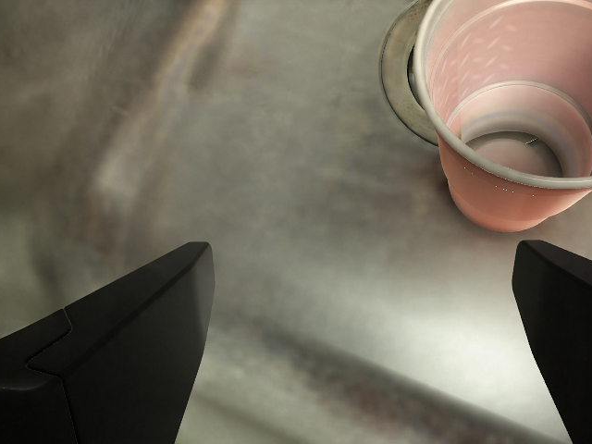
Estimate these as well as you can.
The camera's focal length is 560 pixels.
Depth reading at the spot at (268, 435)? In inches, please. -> 9.3
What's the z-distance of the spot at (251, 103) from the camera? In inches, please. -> 13.6
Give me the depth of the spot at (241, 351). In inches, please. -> 11.7
